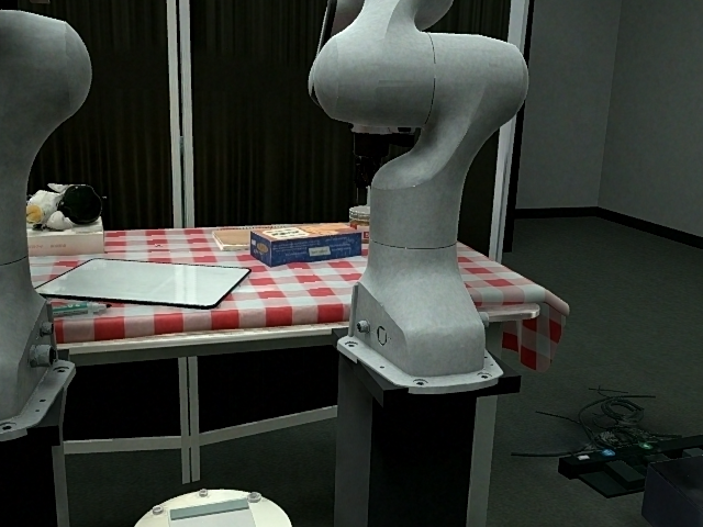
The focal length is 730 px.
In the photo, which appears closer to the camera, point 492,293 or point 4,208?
point 4,208

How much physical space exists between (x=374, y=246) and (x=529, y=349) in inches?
26.13

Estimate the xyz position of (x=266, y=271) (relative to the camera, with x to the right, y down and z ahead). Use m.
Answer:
(-0.154, 0.015, 1.312)

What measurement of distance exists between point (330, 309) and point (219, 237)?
45.7 cm

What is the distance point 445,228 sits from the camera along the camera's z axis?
0.867 metres

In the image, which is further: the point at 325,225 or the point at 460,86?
the point at 325,225

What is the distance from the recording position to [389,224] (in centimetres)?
86.5

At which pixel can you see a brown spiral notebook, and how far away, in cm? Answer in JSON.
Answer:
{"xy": [240, 236], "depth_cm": 152.3}

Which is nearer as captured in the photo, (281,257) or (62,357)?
(62,357)

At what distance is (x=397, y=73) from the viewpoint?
804mm

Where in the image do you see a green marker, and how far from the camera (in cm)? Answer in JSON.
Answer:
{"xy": [56, 310], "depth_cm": 103.2}

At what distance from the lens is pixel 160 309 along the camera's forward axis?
3.574ft

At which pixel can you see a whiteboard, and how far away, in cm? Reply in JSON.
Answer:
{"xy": [146, 286], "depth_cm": 118.4}

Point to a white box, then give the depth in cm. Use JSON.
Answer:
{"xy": [99, 245], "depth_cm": 139.4}

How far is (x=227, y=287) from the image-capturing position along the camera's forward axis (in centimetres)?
119.3

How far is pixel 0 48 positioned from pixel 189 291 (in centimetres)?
54.9

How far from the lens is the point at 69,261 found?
132.0 centimetres

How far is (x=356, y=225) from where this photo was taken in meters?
1.537

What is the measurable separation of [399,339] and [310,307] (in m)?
0.323

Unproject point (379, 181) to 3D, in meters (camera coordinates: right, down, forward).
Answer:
(0.034, -0.098, 0.871)

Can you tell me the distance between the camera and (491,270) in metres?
1.373
